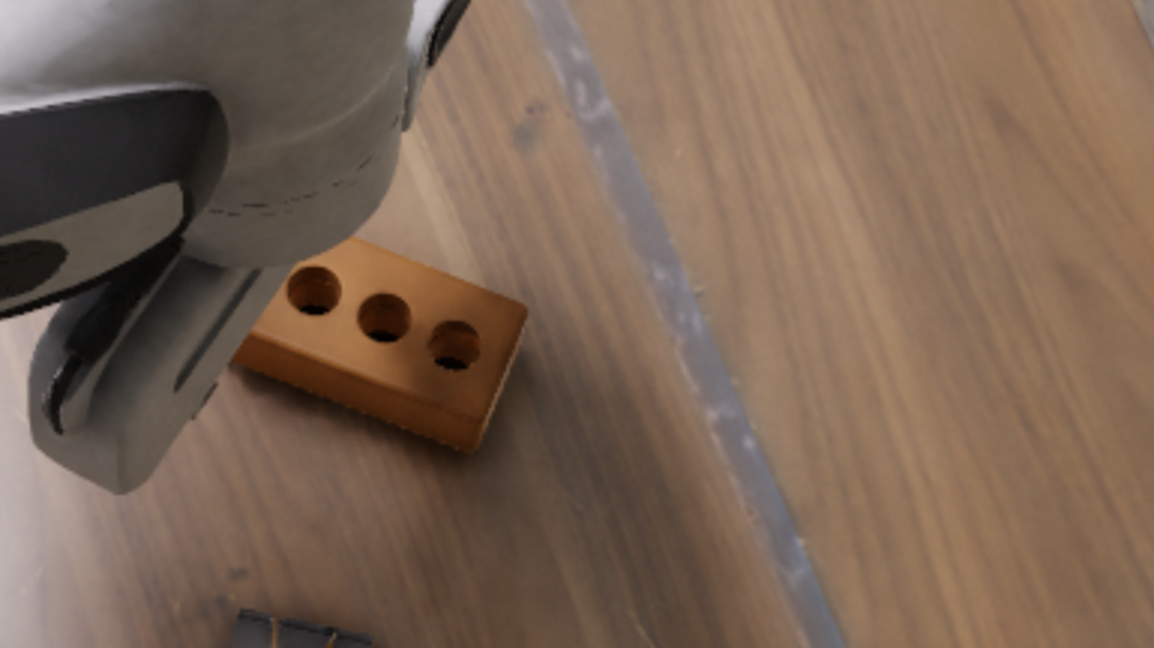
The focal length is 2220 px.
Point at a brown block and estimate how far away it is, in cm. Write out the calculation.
Pixel: (460, 409)
Edges: (354, 407), (411, 261)
Apparent size = √((411 - 354)² + (407 - 261)²) = 157 px
Actual size ≈ 6.2 cm
Distance from the camera = focal length × actual size / apparent size = 2220 × 6.2 / 157 = 87.7 cm
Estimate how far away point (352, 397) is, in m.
0.871
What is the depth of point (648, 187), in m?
0.946
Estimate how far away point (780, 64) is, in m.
0.981
